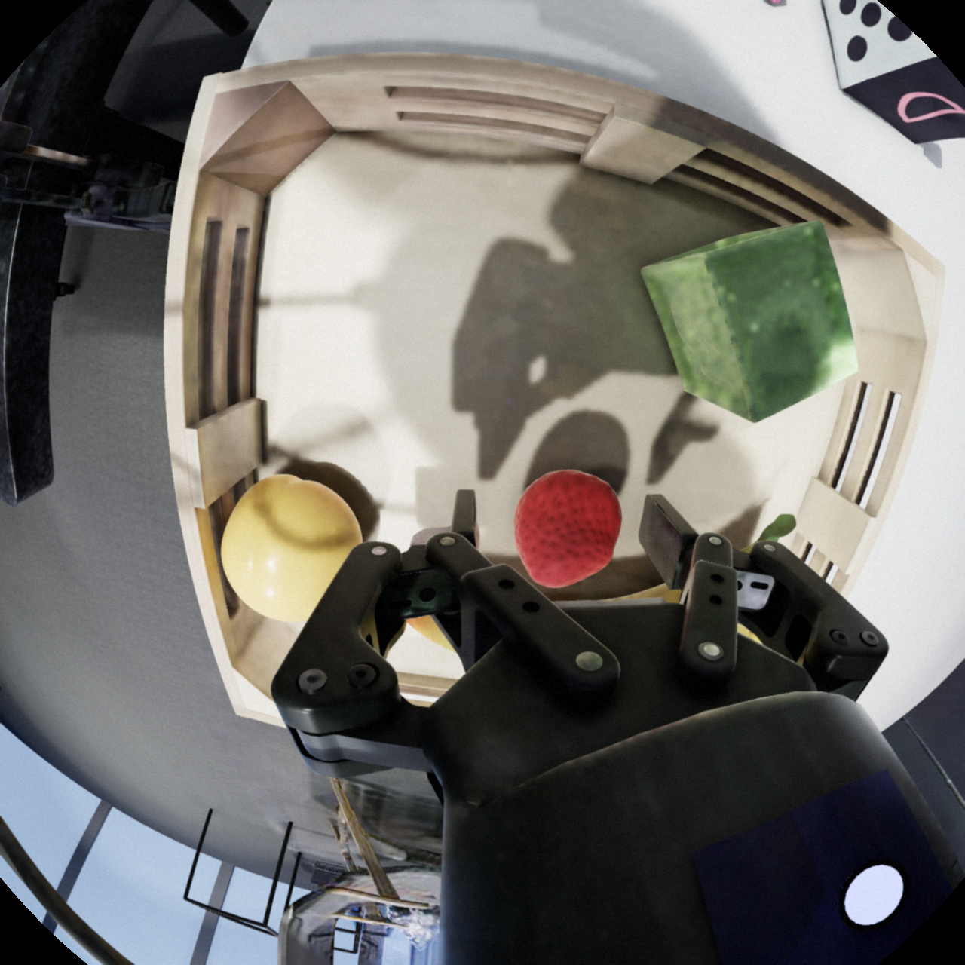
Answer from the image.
Input: how far in front of the tool tip is the point at 349,378, along the approach
[A] 3.2cm
[B] 1.4cm
Output: B
Input: how far in front of the tool tip is the point at 492,192, along the approach
Output: 1.4cm.
Input: how far in front of the tool tip is the point at 350,504, along the approach
[A] 1.5cm
[B] 2.8cm
[C] 5.4cm
Output: A
